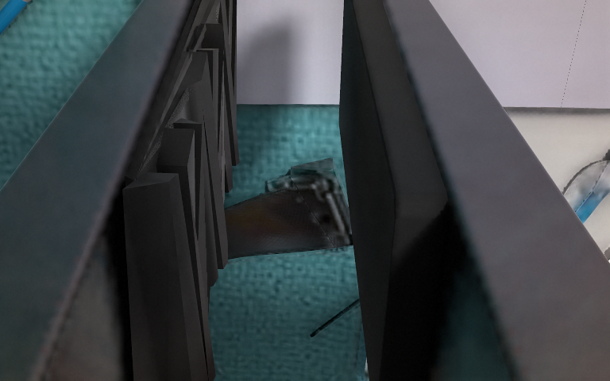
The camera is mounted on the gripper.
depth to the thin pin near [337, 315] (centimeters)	15.7
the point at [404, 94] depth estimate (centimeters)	5.2
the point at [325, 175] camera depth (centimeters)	13.5
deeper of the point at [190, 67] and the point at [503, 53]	point at [503, 53]
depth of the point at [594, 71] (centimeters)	12.2
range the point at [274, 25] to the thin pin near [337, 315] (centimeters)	6.8
